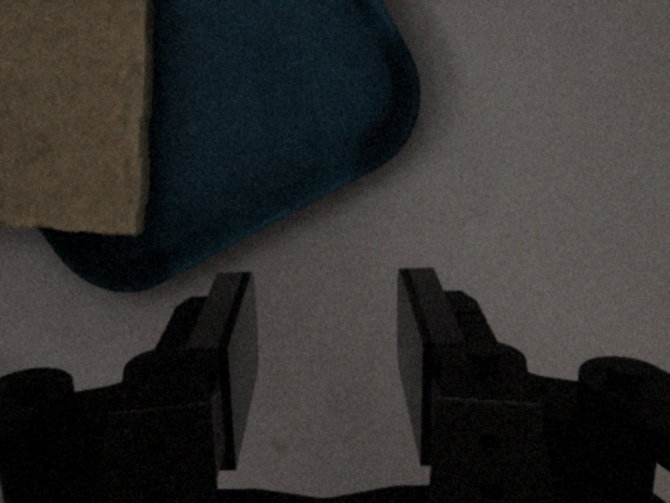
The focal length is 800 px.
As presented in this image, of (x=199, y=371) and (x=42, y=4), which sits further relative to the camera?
(x=42, y=4)

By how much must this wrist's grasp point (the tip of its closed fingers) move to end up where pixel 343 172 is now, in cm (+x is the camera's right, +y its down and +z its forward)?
(0.5, -4.6, 15.6)

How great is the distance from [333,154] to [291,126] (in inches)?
0.80

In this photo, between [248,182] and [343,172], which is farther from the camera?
[248,182]

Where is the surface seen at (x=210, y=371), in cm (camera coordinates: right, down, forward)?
(-1.9, 1.9, 12.4)

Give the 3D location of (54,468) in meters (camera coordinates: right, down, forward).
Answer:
(-0.038, 0.030, 0.109)

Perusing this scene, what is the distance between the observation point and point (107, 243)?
34.9cm

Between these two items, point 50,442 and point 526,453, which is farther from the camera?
point 50,442

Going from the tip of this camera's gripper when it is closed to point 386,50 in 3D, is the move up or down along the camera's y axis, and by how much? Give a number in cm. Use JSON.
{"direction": "up", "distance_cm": 9.1}

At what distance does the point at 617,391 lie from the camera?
0.106 metres

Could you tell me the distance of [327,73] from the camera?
311mm

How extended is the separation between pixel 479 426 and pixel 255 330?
3.06 inches

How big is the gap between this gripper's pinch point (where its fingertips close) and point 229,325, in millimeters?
29

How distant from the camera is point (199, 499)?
78 millimetres

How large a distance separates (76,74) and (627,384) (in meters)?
0.253

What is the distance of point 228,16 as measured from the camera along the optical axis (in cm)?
30.8

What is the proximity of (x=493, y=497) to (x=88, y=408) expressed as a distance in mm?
62

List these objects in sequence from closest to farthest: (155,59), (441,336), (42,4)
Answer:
(441,336) < (42,4) < (155,59)

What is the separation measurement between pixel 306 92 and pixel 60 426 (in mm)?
225

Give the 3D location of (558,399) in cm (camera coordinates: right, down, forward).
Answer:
(3.2, 2.1, 11.4)

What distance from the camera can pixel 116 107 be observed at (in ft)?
1.006

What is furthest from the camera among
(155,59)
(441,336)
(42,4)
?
(155,59)

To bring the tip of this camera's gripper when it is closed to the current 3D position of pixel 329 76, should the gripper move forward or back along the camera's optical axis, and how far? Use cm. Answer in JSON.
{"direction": "forward", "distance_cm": 15.6}

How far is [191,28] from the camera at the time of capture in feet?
1.021

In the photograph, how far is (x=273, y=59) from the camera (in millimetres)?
312

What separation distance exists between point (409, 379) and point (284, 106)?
0.639 feet

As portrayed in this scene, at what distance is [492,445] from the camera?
0.088 m
